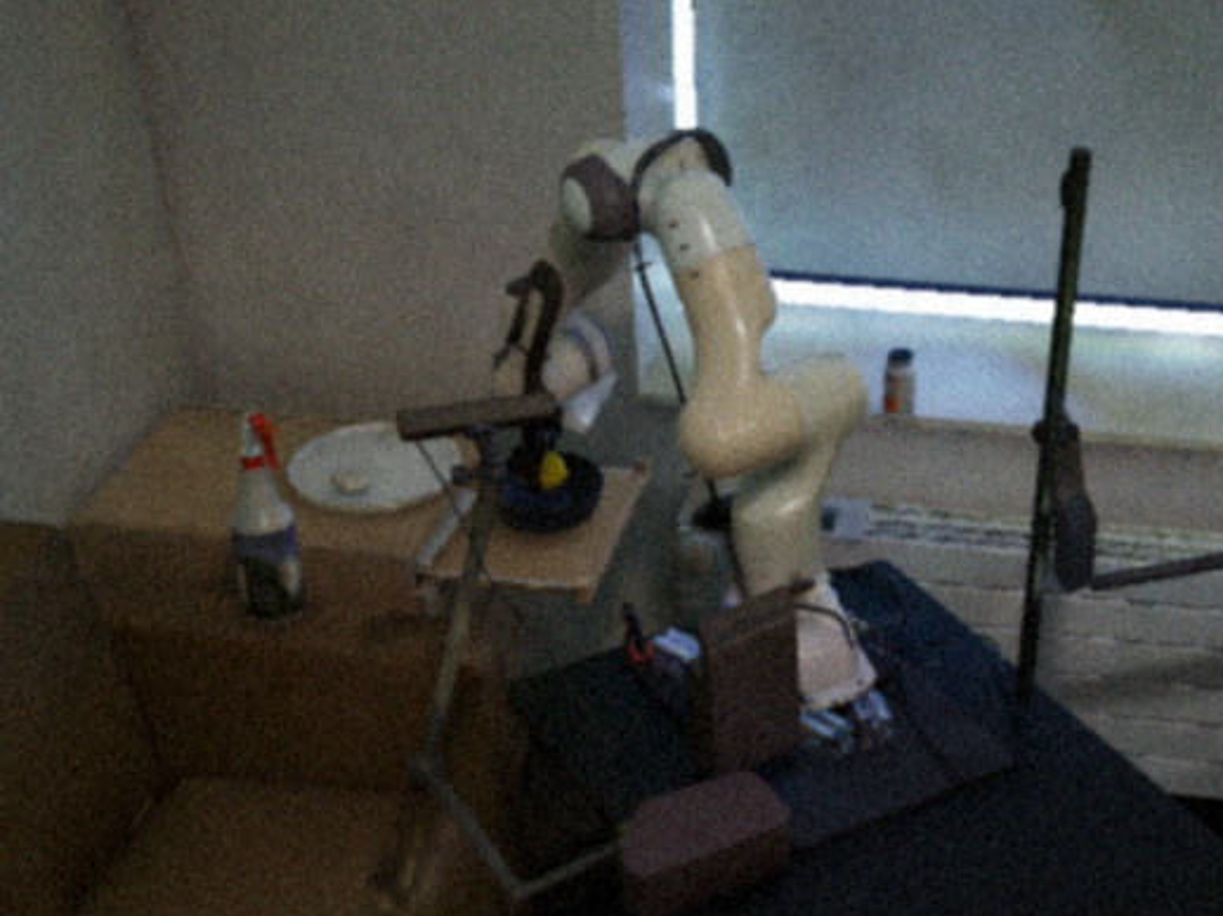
Operator: Which is at less depth: the white spray bottle at 260,579 or the reddish-brown block at 744,843?
Robot: the reddish-brown block
Operator: What would a ruler say the reddish-brown block at 744,843 is, lengthwise?
Robot: approx. 0.7 ft
Operator: Estimate the reddish-brown block at 744,843's real width, not how big it looks in the image.
Robot: approx. 0.4 ft
Operator: What's the actual width across the white spray bottle at 260,579?
Robot: approx. 0.3 ft
Operator: Looking at this picture, how long is the white spray bottle at 260,579?
Robot: approx. 0.7 ft
